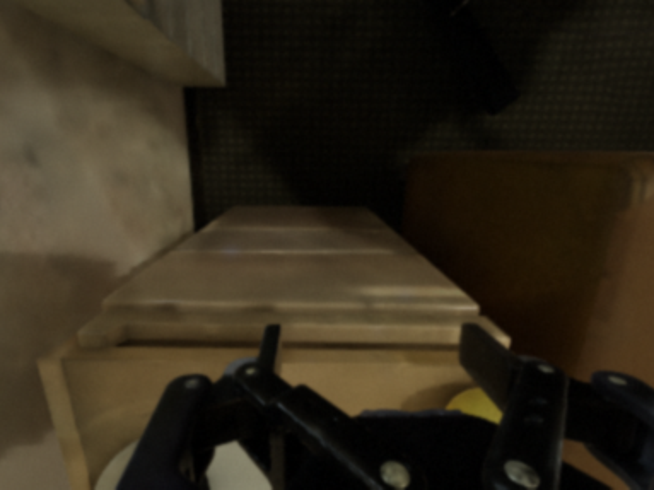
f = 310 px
Prompt: Point (x=502, y=379) and the cabinet drawer at (x=354, y=294): distance?
Response: Approximately 21 cm.

Prompt: Depth to the cabinet drawer at (x=354, y=294), please.
Response: The depth is 33 cm.

Prompt: In this photo, does point (x=490, y=256) lie less than 69 cm from the point the shot was taken from?
Response: Yes

